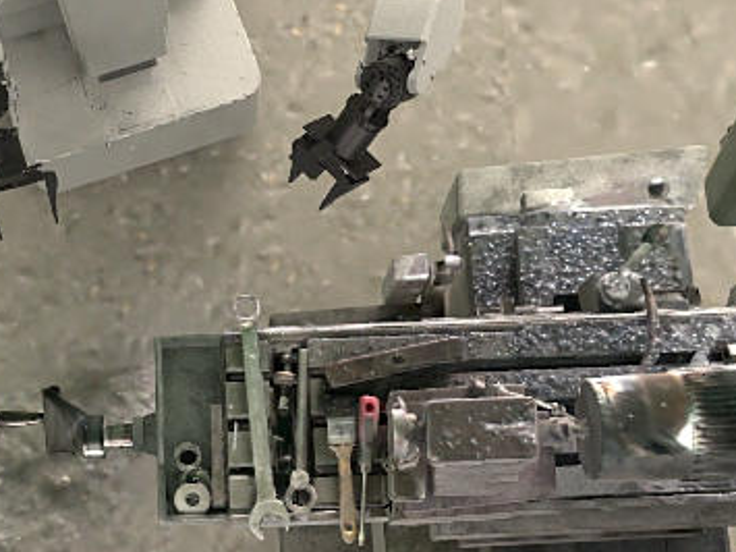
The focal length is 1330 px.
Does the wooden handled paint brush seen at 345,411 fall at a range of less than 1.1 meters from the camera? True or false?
False

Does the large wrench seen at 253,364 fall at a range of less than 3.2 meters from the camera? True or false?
True

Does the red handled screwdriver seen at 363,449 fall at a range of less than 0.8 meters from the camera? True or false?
False

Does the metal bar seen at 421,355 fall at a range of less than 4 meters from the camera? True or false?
True

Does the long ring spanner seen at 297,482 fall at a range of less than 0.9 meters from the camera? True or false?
False

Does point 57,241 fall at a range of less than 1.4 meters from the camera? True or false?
False

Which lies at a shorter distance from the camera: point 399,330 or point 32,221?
Point 399,330

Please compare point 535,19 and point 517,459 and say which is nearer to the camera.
Point 517,459

